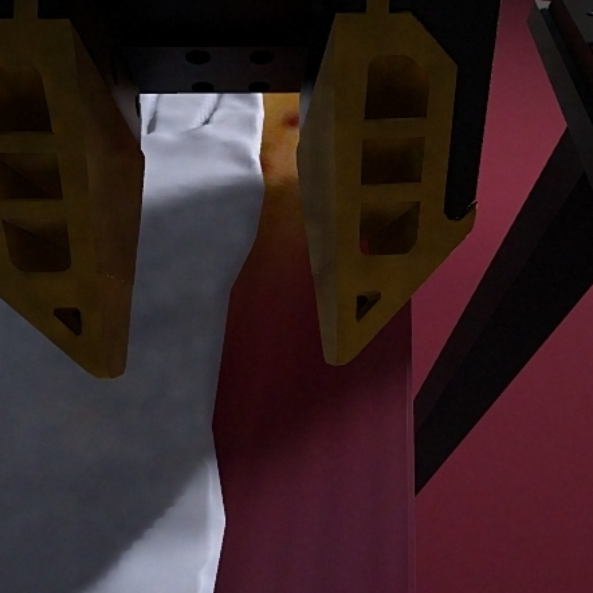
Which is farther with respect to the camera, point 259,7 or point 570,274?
point 570,274

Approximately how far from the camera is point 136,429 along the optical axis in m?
0.117

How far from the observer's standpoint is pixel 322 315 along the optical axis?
105 millimetres

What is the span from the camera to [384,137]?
0.081 meters

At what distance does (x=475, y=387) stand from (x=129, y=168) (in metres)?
0.357

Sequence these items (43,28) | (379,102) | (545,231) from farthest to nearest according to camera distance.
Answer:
(545,231), (379,102), (43,28)

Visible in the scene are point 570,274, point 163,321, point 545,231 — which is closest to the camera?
point 163,321

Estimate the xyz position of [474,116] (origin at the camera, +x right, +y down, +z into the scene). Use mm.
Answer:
(30, -31, 82)

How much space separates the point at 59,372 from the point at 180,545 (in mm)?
55

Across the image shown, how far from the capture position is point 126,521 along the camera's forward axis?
104 millimetres

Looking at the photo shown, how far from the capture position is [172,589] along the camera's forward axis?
0.313 ft

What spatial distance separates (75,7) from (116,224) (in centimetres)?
3.8

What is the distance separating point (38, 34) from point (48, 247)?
0.139 ft

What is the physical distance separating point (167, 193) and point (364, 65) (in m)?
0.114

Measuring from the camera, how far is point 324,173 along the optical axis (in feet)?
0.299

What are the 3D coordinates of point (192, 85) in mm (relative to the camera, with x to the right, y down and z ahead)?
(-30, -60, 132)

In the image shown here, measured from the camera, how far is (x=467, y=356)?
0.368m

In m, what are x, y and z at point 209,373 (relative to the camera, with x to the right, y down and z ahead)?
(-0.024, 0.021, 0.129)

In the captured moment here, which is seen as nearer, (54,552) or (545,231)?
(54,552)

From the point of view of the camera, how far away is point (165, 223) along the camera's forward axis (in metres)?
0.165

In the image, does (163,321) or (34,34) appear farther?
(163,321)

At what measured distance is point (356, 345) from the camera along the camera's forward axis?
3.61 inches
